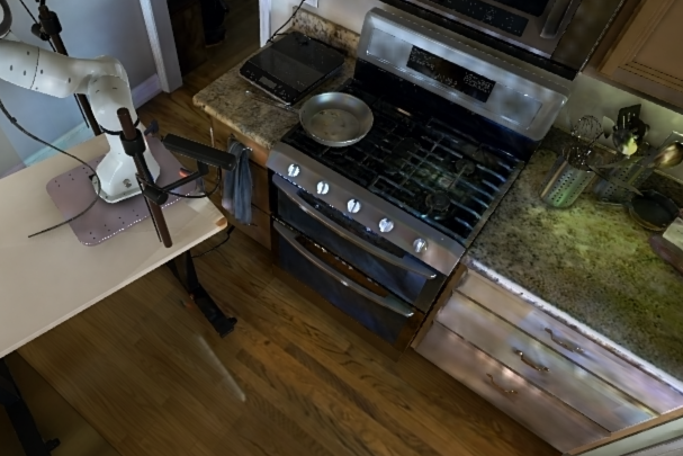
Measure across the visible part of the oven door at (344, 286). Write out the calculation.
Real size: about 74.5 cm
Edge pixels: (270, 237), (415, 334)
Size in pixels = sqrt((415 - 270)^2 + (334 - 237)^2) = 174 px
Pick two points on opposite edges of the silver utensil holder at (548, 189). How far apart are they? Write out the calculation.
Real size: about 12.0 cm
Edge pixels: (551, 168), (581, 192)
Size in pixels = sqrt((581 - 551)^2 + (192 - 168)^2) = 38 px
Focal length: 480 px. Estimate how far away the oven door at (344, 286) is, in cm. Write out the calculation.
Depth = focal length * real size / size in pixels = 480 * 74.5 / 174 = 205.5 cm
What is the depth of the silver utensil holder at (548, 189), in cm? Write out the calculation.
Depth = focal length * real size / size in pixels = 480 * 12.0 / 38 = 151.6 cm
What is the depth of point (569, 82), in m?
1.590
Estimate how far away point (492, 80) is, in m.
1.596
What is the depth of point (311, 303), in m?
2.399
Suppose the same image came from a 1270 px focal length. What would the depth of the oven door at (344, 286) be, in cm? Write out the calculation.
Depth = focal length * real size / size in pixels = 1270 * 74.5 / 174 = 543.8 cm
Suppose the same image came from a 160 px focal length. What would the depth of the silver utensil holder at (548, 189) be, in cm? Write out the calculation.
Depth = focal length * real size / size in pixels = 160 * 12.0 / 38 = 50.5 cm
